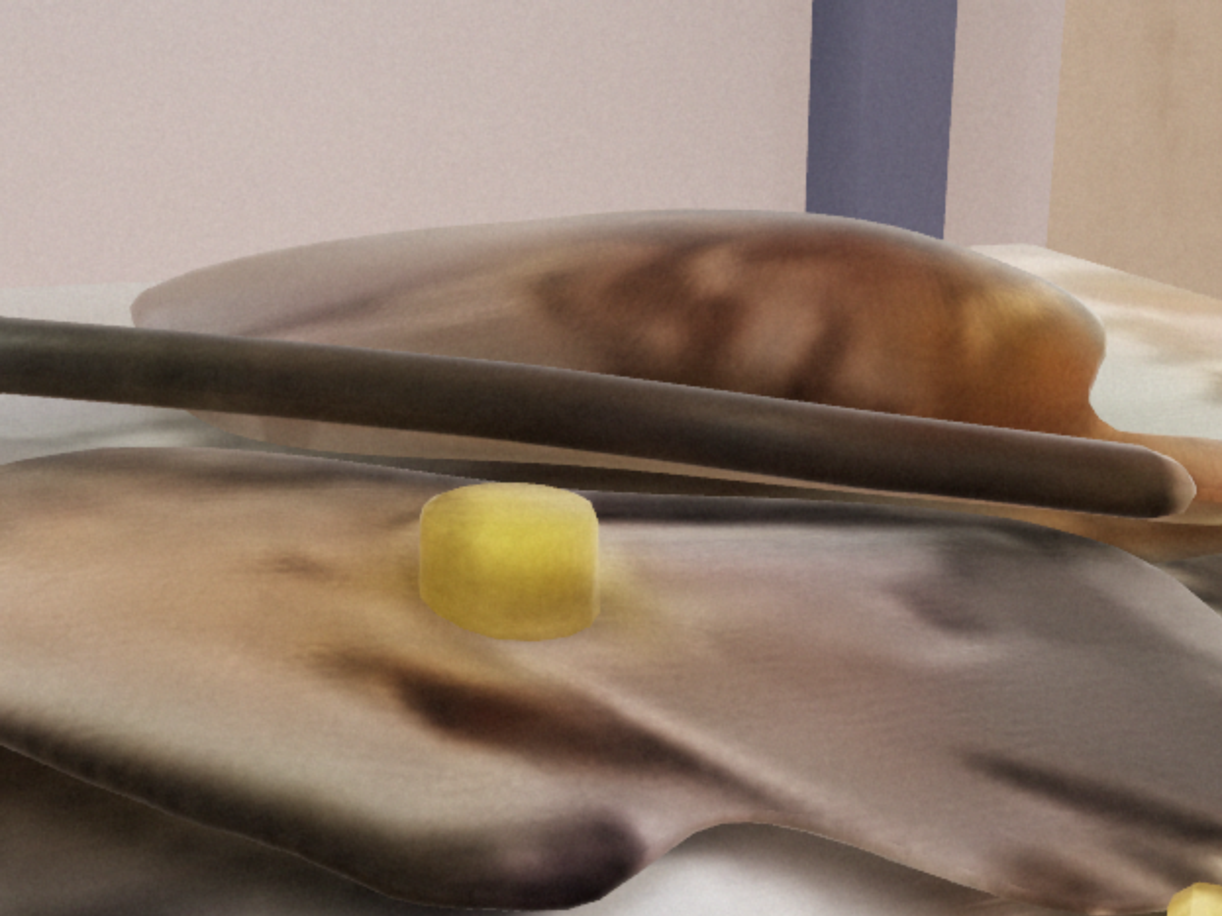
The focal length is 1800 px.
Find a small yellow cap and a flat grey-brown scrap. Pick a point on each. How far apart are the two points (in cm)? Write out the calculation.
Small yellow cap: at (536, 532), depth ~ 21.9 cm
Flat grey-brown scrap: at (834, 673), depth ~ 22.1 cm
Gap in the image plane ~ 4.0 cm
Depth gap = 22.1 - 21.9 = 0.2 cm
Total distance = sqrt(gap in the image plane**2 + depth gap**2) = sqrt(4.0**2 + 0.2**2) = 4.0 cm
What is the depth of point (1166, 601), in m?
0.25
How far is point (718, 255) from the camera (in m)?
0.29
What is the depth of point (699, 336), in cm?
28.0
